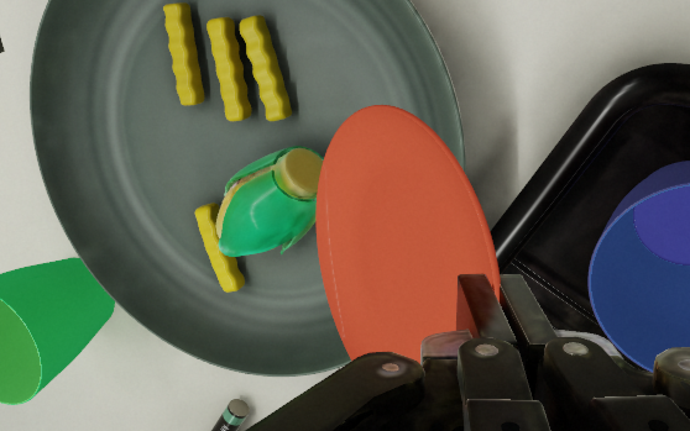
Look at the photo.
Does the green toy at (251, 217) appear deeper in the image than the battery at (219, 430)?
No

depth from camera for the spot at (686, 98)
Roughly 25.9 centimetres

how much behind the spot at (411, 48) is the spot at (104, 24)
Roughly 6.0 centimetres

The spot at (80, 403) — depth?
Roughly 50.5 centimetres

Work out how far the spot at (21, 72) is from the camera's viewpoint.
Roughly 42.4 centimetres

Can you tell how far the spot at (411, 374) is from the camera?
Roughly 11.7 centimetres

